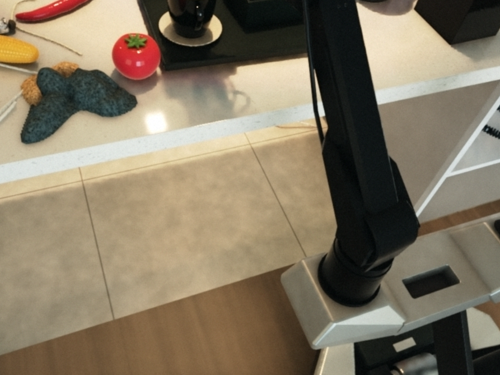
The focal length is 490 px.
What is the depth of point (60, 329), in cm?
133.0
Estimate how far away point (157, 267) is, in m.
1.478
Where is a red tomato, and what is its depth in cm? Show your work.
Location: (139, 47)
Edge pixels: (111, 56), (160, 56)
Apparent size = 160 - 111 = 49 px
True size: about 7.9 cm
Depth = focal length * true size / apparent size = 490 * 7.9 / 49 = 79.0 cm
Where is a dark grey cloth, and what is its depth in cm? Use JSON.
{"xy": [53, 107], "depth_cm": 75.2}
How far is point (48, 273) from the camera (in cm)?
142.4
